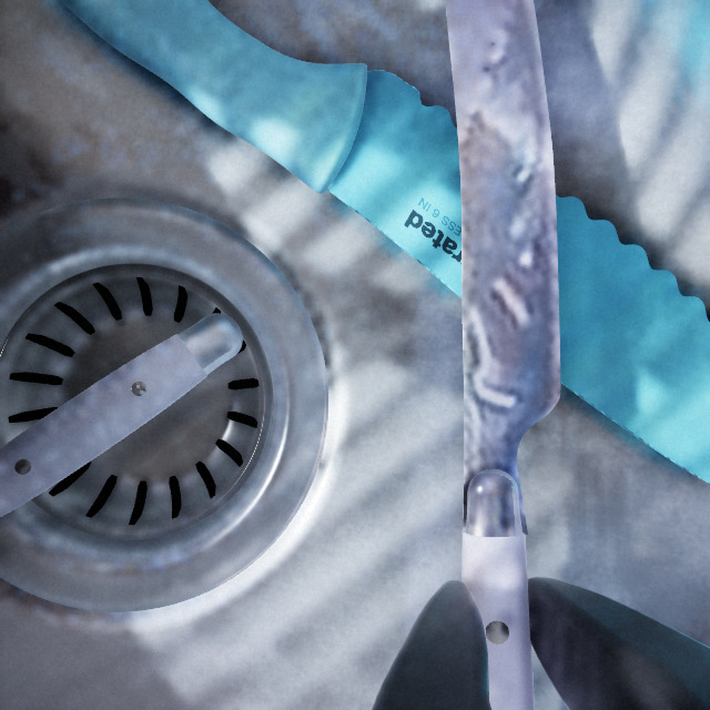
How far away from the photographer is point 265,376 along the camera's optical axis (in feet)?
0.636

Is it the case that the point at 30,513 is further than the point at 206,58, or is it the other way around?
the point at 30,513

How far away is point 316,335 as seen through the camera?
18.6cm

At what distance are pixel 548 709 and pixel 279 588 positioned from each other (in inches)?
3.18

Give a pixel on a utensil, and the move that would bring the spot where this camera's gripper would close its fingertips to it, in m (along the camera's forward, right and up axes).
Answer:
[49, 460], offset (0.026, -0.111, 0.028)

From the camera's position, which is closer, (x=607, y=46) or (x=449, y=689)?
(x=449, y=689)

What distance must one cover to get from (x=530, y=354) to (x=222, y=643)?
115 millimetres

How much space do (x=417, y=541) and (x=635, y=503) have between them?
6.1cm

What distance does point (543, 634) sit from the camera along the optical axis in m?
0.135

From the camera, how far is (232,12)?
7.05 inches

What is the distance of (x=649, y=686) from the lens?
98 millimetres

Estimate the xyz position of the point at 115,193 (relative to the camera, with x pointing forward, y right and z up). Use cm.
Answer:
(18.2, -6.5, 4.4)

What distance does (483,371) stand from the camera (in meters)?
0.145

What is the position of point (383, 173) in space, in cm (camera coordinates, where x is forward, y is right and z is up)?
(17.0, 0.7, 4.6)

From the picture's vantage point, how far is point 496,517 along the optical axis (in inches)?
5.60

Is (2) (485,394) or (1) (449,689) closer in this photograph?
(1) (449,689)

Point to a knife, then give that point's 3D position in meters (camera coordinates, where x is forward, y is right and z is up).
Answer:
(523, 333), at (0.144, 0.036, 0.005)

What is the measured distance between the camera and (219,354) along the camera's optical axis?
18.7 cm

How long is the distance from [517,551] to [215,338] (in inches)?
3.84
